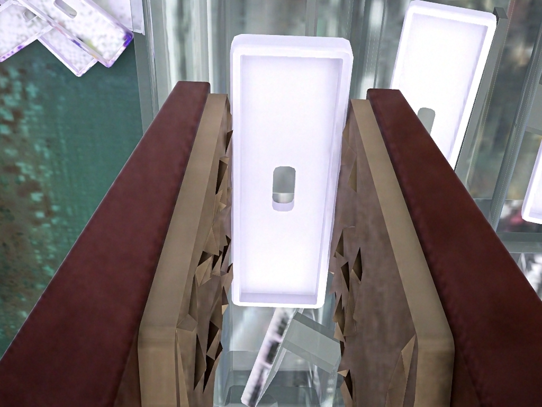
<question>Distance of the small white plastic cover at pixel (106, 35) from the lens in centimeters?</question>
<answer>17.1 cm</answer>
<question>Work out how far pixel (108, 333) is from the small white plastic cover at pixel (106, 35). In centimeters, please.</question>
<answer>15.3 cm</answer>
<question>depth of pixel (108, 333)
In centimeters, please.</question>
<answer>3.2 cm</answer>
